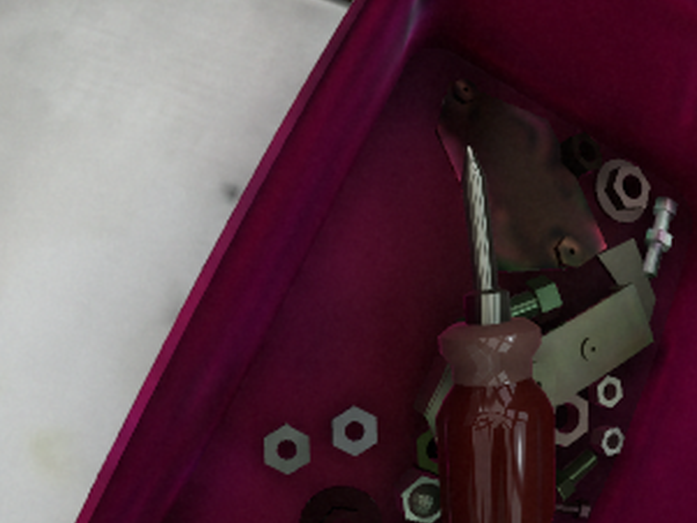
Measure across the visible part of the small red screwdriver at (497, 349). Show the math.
Actual size ≈ 2.3 cm
Edge pixels: (439, 349), (539, 349)
Size in the image = 539 - 439 = 100 px
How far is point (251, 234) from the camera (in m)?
0.101
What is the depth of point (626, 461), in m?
0.153
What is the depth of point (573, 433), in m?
0.150
